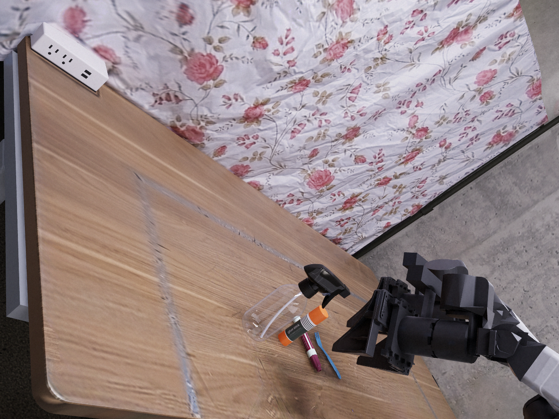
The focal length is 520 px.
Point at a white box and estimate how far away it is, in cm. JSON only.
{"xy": [67, 49], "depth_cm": 95.1}
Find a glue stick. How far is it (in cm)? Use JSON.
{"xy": [289, 332], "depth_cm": 98.3}
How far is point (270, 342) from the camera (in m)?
0.956
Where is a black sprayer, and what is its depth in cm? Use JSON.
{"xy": [327, 287], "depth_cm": 86.8}
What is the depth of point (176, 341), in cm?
72.7
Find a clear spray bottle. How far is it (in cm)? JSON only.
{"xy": [269, 312], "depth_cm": 87.5}
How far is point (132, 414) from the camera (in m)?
0.591
